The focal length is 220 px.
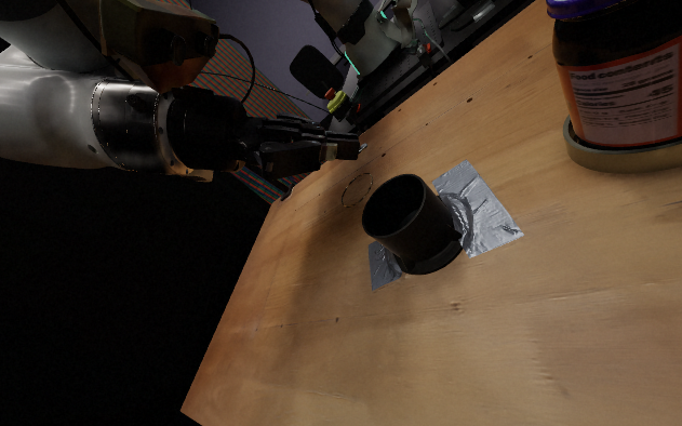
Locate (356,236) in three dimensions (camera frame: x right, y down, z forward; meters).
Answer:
(0.024, 0.038, 0.361)

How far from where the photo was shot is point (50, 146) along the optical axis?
0.19 m

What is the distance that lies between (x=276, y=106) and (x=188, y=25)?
1.40 meters

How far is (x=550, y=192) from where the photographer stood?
195 millimetres

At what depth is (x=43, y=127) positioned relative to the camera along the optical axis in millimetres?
181

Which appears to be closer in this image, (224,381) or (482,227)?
(482,227)

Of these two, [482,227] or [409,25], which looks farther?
[409,25]

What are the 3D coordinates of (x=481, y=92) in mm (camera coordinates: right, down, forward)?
(205, -176, 330)

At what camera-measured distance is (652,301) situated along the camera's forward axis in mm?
128

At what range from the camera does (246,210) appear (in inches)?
32.82

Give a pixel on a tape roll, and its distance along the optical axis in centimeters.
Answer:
(623, 160), 15.8 centimeters

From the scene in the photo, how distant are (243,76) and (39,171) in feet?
3.71

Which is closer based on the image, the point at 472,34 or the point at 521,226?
the point at 521,226

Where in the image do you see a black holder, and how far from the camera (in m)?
(418, 223), 0.205 m

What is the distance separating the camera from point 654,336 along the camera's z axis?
122mm

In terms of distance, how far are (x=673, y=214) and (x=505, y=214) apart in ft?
0.29

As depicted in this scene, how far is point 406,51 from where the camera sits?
0.65 m

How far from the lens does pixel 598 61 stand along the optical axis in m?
0.12

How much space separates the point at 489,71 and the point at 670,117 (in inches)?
10.53
